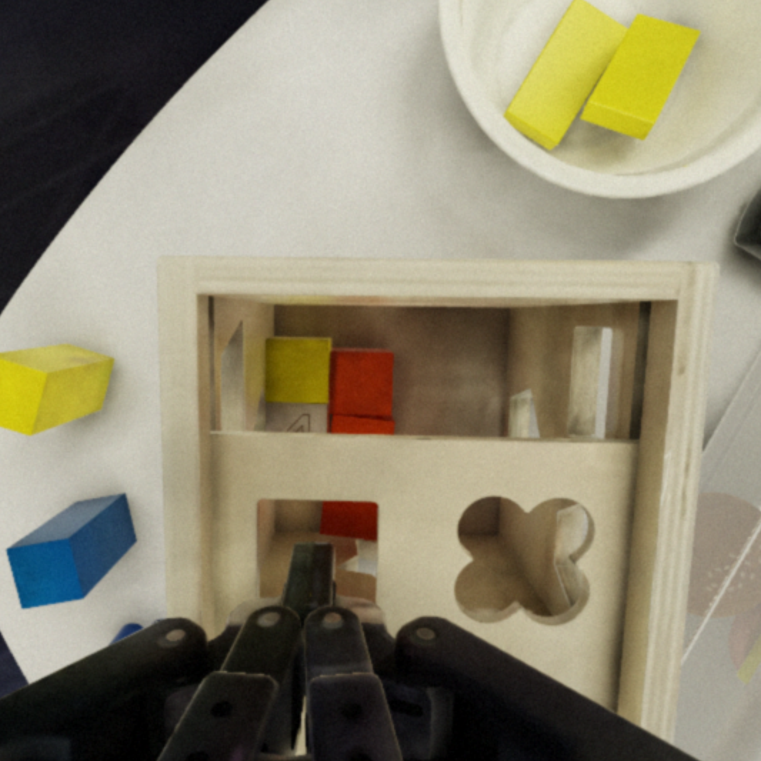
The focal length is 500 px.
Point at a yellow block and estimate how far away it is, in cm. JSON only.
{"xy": [581, 49], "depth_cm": 23.5}
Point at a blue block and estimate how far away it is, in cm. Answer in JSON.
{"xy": [46, 573], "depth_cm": 22.3}
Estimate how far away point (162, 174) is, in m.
0.260
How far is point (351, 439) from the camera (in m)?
0.140
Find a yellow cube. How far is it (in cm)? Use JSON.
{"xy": [291, 364], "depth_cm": 22.6}
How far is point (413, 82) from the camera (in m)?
0.253
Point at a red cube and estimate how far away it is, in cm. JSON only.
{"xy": [354, 367], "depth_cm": 22.6}
